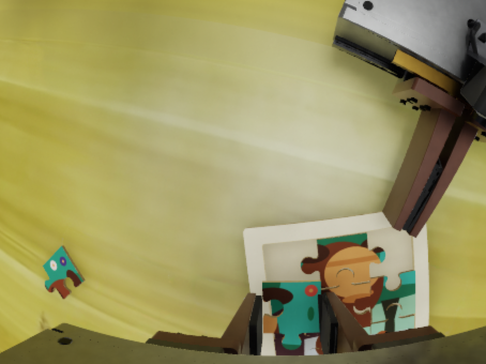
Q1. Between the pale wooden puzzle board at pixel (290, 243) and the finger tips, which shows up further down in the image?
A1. In the image, the finger tips appear further down.

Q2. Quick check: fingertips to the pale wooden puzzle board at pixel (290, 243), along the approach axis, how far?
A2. Around 0.026 meters forward.

